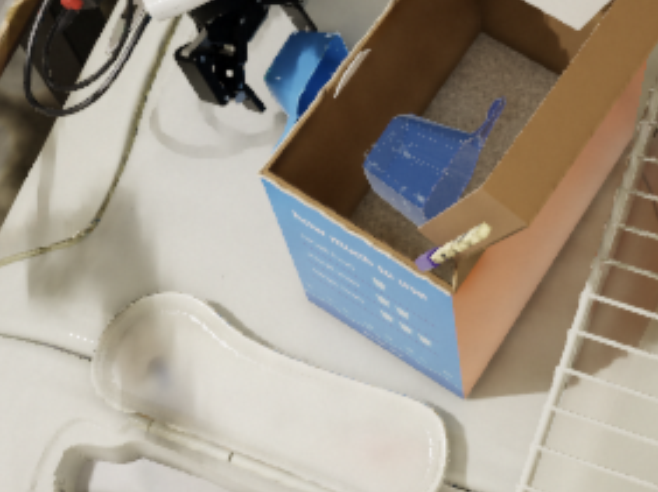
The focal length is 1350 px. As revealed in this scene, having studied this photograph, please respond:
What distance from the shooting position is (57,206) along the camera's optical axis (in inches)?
50.17

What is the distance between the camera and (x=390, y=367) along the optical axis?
114.2 centimetres

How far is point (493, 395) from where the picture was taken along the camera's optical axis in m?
1.122

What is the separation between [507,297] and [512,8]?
0.817 feet

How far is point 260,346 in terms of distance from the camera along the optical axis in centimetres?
113.7

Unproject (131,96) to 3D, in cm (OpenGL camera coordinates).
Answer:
(-18.4, 14.0, -128.5)

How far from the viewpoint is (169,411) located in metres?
1.142

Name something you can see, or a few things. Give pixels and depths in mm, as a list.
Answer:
- detergent box (439, 299): 928 mm

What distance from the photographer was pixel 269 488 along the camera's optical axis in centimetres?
112.0

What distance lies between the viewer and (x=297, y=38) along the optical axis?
1213 mm

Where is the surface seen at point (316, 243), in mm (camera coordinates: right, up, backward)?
(-9, 2, -1007)

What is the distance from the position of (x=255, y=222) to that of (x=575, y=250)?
0.284 meters

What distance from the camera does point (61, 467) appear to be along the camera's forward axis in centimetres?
115.6

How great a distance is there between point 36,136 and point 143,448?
1.355 m

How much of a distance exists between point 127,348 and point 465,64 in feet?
1.251
